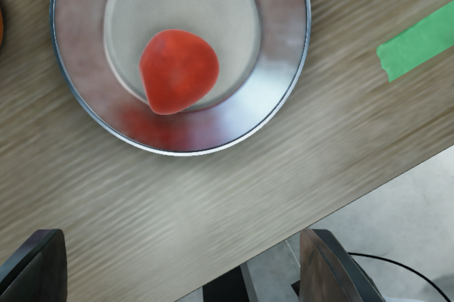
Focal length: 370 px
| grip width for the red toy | 4.2 centimetres |
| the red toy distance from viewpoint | 18.3 centimetres |
